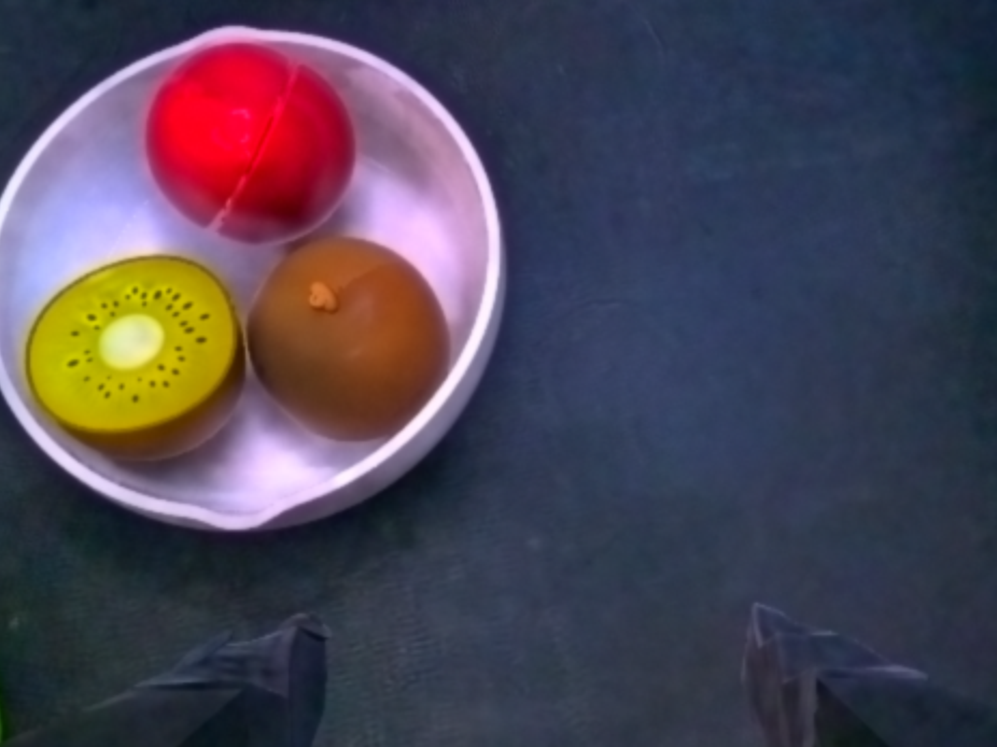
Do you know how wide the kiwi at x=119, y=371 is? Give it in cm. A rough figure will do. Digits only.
4
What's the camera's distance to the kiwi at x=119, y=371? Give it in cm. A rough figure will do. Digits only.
24
